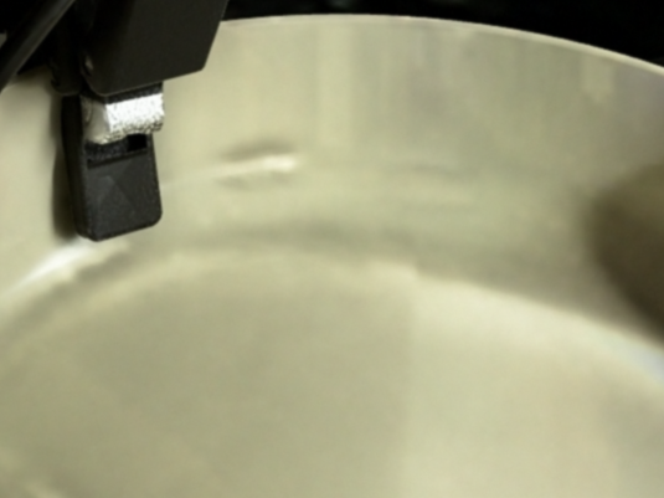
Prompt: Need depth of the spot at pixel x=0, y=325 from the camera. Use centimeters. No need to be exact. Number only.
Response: 57

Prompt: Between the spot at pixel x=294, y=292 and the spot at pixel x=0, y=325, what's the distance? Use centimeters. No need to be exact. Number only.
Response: 7

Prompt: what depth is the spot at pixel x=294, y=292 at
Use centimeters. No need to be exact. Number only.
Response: 59

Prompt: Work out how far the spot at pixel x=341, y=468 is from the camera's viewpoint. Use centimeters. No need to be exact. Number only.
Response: 55

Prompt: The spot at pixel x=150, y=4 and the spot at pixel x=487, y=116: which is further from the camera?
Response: spot at pixel x=487, y=116

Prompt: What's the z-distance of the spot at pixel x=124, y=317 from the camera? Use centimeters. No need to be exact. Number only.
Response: 58

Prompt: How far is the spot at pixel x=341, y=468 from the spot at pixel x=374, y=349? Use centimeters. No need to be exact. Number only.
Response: 4

